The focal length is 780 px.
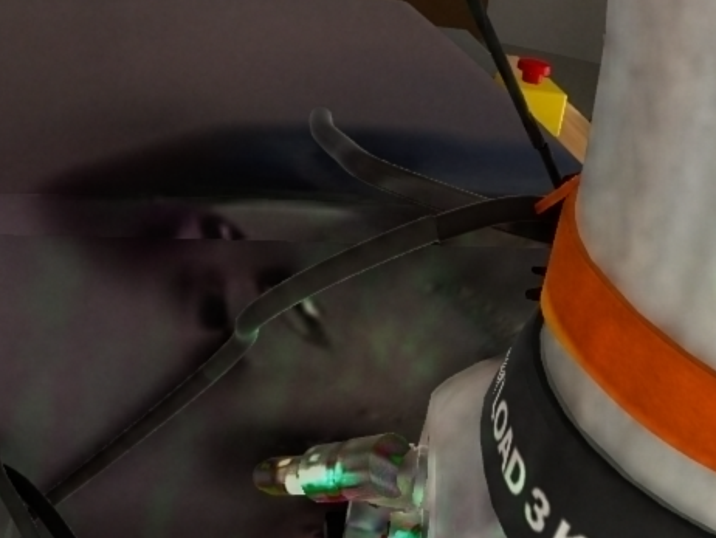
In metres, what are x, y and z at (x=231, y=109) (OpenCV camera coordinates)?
(-0.046, -0.059, 0.280)

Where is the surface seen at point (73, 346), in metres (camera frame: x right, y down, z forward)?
(-0.094, 0.026, 0.244)

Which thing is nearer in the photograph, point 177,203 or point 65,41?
point 177,203

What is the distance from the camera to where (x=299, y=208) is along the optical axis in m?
0.216

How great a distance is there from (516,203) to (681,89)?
0.271 ft

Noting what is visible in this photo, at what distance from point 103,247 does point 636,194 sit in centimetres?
15.5

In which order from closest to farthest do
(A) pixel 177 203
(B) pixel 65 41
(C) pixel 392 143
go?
(A) pixel 177 203
(C) pixel 392 143
(B) pixel 65 41

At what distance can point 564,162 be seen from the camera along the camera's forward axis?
10.59 inches

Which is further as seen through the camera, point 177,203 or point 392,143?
point 392,143

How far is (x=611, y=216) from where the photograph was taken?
13.7 cm

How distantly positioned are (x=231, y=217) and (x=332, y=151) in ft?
0.119

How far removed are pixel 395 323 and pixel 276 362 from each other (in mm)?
42

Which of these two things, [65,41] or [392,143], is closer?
[392,143]

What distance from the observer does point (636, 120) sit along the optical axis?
125 millimetres

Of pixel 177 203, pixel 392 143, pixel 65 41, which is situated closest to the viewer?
pixel 177 203

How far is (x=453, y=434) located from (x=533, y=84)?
714mm

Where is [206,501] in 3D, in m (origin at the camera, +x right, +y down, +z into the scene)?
(-0.061, 0.096, 0.306)

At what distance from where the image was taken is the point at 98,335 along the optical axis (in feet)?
0.795

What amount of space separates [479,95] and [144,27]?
0.589 ft

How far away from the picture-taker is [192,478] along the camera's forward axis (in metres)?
0.295

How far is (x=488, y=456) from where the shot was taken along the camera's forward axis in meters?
0.184

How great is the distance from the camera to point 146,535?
31.7 centimetres

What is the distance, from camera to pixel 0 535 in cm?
26.9
